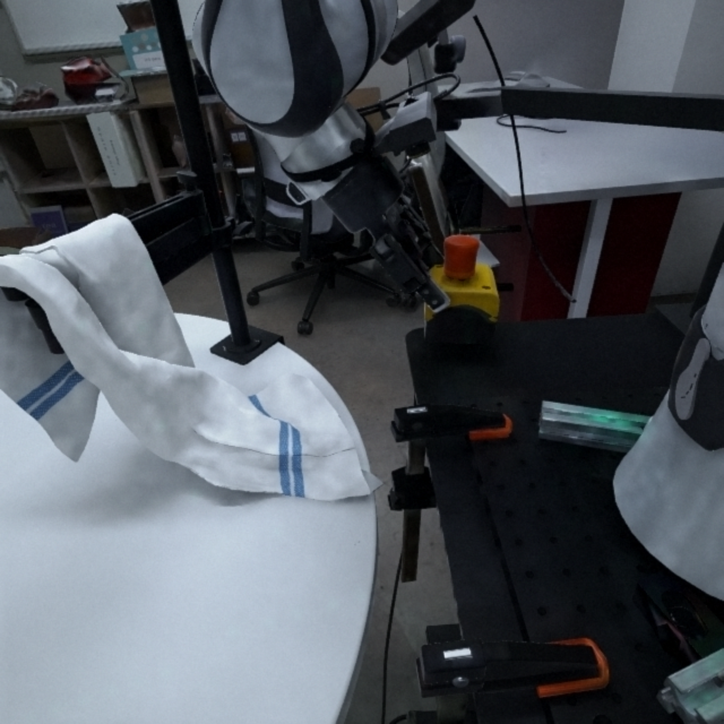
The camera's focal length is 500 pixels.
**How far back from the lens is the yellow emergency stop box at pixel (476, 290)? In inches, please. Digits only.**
20.7

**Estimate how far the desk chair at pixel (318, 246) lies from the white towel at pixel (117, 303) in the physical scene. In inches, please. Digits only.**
65.6

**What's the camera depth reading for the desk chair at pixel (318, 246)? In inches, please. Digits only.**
82.7

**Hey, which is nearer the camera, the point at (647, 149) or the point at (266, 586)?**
point at (266, 586)

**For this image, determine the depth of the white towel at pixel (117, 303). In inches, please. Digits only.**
19.3

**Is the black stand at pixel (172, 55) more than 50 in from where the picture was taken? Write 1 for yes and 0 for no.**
0

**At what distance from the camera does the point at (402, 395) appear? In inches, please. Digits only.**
68.5

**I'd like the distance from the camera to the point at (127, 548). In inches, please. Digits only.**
19.0

